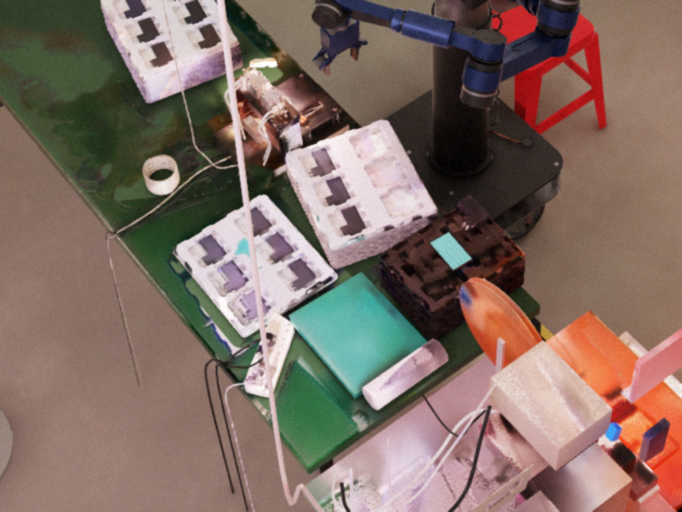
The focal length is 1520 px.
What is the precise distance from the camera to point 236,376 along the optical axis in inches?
142.12

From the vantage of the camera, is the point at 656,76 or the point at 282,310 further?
the point at 656,76

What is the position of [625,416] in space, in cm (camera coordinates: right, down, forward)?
(65.8, 37.1, 351.4)

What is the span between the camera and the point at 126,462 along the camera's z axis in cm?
436.1

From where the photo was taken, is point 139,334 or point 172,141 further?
point 139,334

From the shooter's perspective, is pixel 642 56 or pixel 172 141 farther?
pixel 642 56

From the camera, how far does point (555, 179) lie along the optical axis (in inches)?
175.44

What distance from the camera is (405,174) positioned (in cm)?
380.9

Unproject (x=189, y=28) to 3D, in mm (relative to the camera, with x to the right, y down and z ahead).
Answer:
(-409, -615, 4105)

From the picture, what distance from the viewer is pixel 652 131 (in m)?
4.93

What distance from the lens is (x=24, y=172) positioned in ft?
16.33

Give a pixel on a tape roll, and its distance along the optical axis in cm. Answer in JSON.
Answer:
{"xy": [148, 168], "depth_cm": 394.0}

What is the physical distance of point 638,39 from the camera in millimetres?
5156

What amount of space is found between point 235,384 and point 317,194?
1.797 ft

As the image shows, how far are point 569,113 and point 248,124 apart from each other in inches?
50.20

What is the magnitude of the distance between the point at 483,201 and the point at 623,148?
2.520ft

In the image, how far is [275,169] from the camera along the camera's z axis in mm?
3900

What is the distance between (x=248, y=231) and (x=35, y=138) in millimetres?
1806
